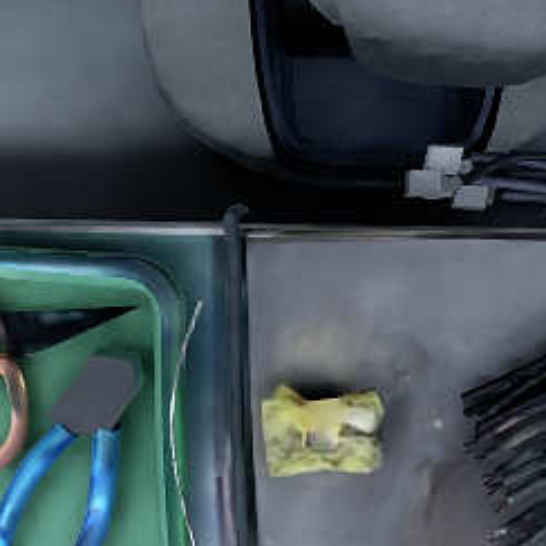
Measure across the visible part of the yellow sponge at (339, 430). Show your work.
Actual span: about 4.2 cm
Edge pixels: (264, 430), (382, 430)
Apparent span = 382 - 264 = 118 px
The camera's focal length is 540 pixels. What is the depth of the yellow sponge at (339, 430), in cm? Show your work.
Distance = focal length * actual span / apparent span = 540 * 4.2 / 118 = 19.2 cm
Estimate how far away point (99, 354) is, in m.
0.181
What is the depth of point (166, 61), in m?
0.599
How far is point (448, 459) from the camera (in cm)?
19.7
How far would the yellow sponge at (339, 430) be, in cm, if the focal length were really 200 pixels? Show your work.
Distance = focal length * actual span / apparent span = 200 * 4.2 / 118 = 7.1 cm
